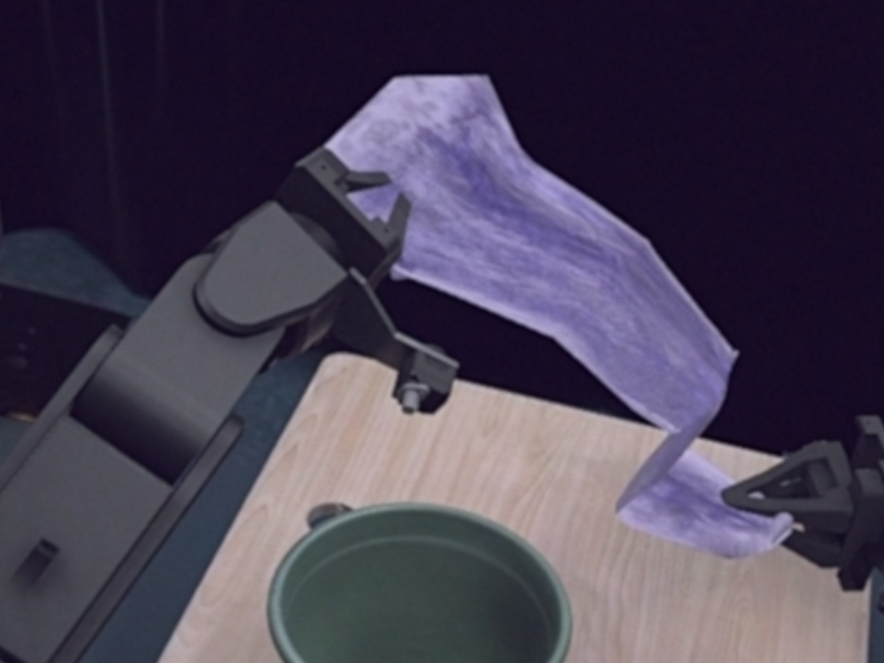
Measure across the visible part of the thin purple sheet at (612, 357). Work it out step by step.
True size ≈ 36.4 cm
Opposite edges: (371, 100), (782, 539)
Size in the image = √((782 - 371)² + (539 - 100)²) = 601 px
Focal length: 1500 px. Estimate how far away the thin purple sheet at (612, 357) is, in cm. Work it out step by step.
Depth = focal length × true size / size in the image = 1500 × 36.4 / 601 = 90.8 cm
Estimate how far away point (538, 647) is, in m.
1.143
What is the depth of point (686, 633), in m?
1.375
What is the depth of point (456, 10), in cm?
219.8
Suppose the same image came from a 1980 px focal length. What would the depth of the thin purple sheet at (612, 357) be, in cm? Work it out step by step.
Depth = focal length × true size / size in the image = 1980 × 36.4 / 601 = 119.9 cm
